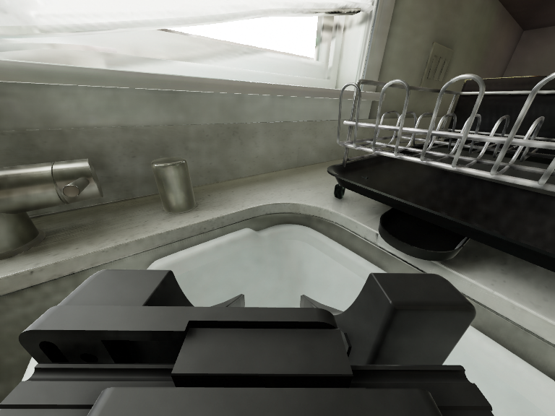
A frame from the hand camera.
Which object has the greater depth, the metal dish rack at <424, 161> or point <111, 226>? point <111, 226>
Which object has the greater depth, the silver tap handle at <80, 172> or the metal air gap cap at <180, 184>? metal air gap cap
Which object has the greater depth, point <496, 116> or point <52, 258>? point <496, 116>
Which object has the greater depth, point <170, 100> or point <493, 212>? point <170, 100>
